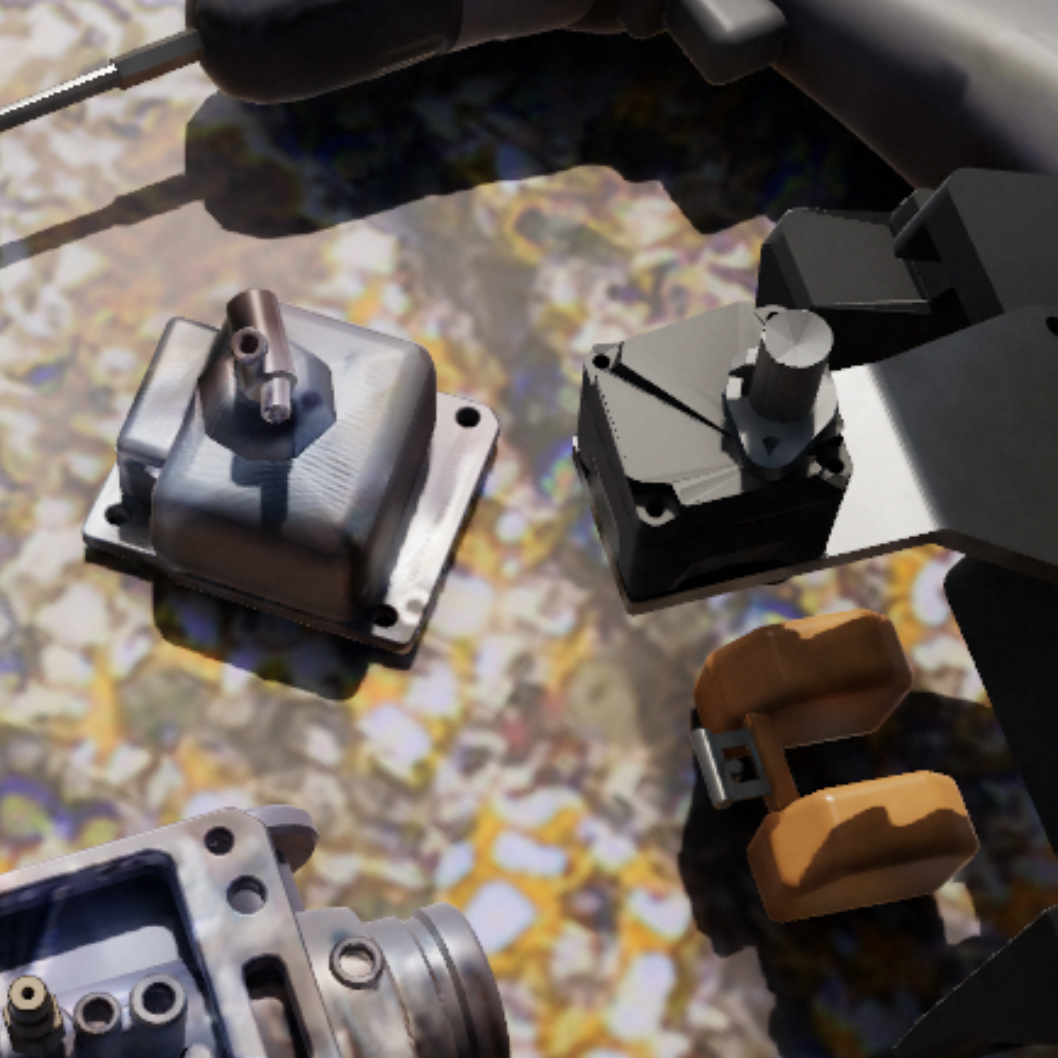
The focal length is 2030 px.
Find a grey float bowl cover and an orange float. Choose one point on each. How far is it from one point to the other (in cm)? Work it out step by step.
Grey float bowl cover: pixel (340, 481), depth ≈ 37.3 cm
Orange float: pixel (815, 693), depth ≈ 35.8 cm
Gap in the image plane ≈ 9.2 cm
Depth gap = 37.3 − 35.8 = 1.5 cm
Total distance = √(gap in the image plane² + depth gap²) = √(9.2² + 1.5²) = 9.3 cm
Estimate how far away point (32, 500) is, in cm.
40.0
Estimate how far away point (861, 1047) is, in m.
0.357
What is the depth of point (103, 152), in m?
0.437
